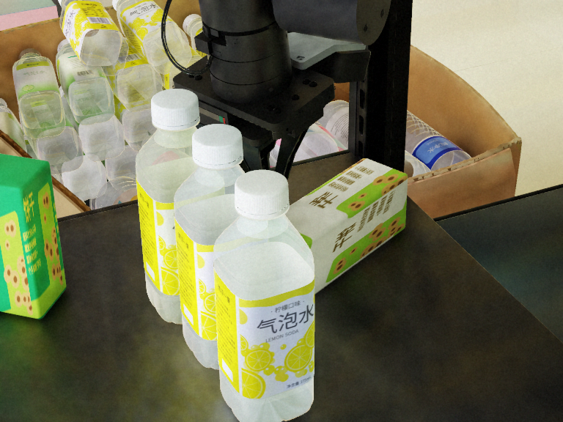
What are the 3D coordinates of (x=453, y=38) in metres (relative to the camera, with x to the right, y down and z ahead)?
(0.383, -0.384, 2.603)

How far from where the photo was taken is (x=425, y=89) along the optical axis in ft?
4.832

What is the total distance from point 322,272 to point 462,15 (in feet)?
6.406

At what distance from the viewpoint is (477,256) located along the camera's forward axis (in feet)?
3.567

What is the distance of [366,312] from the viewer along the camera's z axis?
2.786ft

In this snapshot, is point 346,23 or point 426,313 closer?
point 346,23

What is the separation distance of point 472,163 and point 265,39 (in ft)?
1.735

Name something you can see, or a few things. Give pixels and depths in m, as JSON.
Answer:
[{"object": "clear bottle", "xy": [97, 39], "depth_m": 1.464}]

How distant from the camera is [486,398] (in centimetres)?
76.9

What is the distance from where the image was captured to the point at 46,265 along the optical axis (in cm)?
83.7

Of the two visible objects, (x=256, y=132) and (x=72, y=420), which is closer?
(x=72, y=420)

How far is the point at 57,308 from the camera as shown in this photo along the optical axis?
0.857m

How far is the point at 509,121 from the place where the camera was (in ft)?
7.444

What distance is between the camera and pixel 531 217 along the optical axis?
3.752 feet

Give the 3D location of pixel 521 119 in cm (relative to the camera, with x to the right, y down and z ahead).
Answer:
(46.7, -17.9, 227.6)

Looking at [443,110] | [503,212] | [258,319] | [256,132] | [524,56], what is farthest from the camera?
[524,56]

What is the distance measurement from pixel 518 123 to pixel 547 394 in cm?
154.3

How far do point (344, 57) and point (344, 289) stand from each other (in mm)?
172
